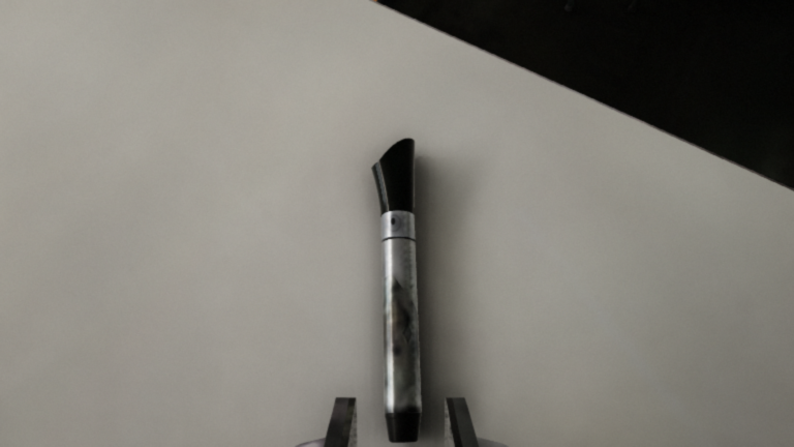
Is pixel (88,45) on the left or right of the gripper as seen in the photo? Left
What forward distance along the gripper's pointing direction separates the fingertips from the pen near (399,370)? Roughly 0.019 m
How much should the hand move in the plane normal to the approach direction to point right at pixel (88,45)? Left 0.176 m, up 0.164 m
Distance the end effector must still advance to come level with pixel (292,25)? Roughly 0.122 m
